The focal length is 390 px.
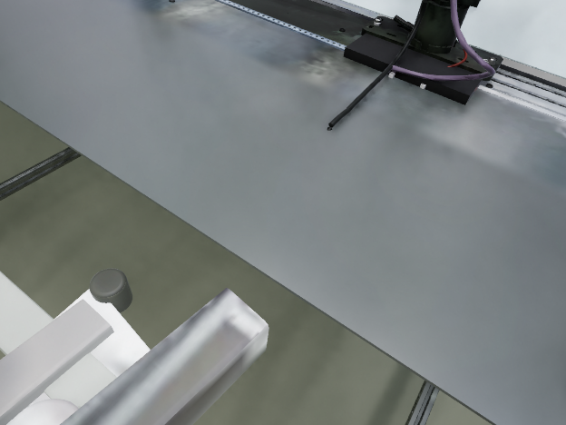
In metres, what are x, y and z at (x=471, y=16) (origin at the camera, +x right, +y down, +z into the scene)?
(0.340, -0.353, 0.716)

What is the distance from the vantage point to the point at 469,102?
0.512 m

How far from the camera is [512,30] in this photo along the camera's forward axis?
0.691 m

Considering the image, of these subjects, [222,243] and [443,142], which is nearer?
[222,243]

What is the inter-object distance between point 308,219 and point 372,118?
18.5 centimetres

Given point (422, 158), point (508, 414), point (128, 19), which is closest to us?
point (508, 414)

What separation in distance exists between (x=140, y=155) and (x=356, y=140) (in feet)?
0.744

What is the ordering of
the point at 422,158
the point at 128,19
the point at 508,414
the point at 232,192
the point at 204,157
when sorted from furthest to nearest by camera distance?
the point at 128,19 > the point at 422,158 > the point at 204,157 > the point at 232,192 > the point at 508,414

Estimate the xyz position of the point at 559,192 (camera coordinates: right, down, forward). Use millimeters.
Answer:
(284, -21, 407)

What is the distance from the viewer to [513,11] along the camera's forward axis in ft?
2.485

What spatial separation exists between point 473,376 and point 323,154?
23.9 cm

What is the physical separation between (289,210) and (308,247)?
0.043m

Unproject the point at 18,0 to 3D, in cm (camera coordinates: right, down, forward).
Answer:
(-39.3, -31.5, 58.6)

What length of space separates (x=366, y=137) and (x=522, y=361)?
10.19 inches

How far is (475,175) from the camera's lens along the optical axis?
16.21 inches

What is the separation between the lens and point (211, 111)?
444mm

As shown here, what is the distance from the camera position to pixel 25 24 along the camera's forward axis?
1.762 ft

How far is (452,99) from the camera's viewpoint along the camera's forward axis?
511 millimetres

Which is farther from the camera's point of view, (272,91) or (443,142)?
(272,91)

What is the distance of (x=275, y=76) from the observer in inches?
20.01

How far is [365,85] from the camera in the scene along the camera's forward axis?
1.689ft

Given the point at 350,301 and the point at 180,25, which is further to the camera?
the point at 180,25

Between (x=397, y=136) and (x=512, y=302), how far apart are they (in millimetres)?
213
